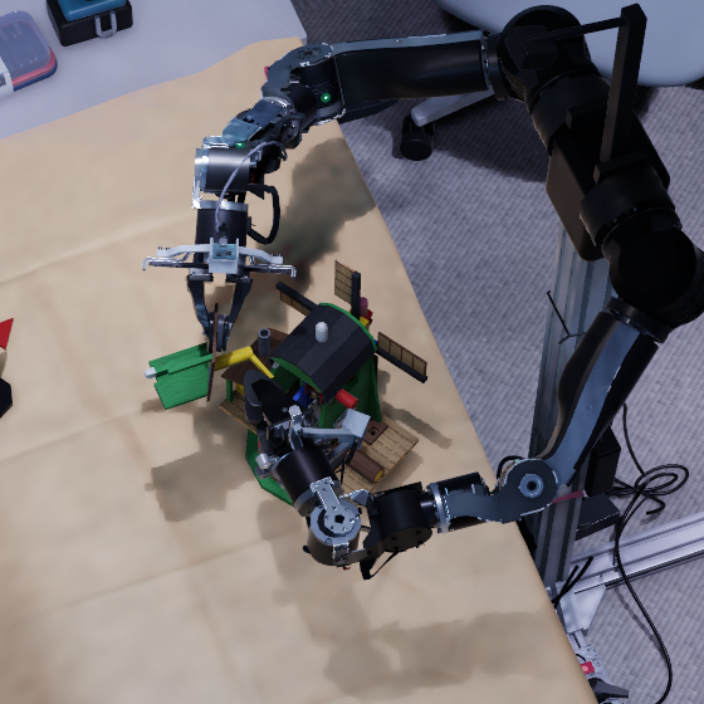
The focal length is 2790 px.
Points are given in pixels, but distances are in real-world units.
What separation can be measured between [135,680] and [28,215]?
0.683 meters

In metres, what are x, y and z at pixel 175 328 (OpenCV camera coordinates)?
(-0.222, -0.029, 3.512)

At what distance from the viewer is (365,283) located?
355.2 centimetres

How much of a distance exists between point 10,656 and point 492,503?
63.4cm

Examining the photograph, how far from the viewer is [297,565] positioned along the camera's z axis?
131.17 inches

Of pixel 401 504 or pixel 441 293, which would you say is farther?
pixel 441 293

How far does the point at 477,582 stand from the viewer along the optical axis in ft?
10.898

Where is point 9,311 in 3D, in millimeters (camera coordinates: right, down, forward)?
(-432, -52, 3523)

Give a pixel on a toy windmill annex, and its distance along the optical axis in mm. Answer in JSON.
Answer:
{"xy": [172, 370], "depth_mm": 3060}

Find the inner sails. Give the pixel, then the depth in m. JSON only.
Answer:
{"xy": [419, 371], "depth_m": 3.256}

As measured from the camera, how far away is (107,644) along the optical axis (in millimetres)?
3272

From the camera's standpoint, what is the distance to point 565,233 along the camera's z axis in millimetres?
3280

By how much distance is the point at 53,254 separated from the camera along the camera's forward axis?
3.571m

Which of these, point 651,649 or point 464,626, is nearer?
point 464,626

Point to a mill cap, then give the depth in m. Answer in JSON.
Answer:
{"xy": [312, 360], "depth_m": 3.211}

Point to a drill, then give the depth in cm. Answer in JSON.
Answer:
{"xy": [111, 9], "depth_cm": 372.9}

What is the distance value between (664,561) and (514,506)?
114.9 cm

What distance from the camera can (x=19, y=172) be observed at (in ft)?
11.943

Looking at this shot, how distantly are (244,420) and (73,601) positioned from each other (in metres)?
0.300

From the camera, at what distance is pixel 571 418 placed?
302.1 cm

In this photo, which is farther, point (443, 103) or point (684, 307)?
point (443, 103)
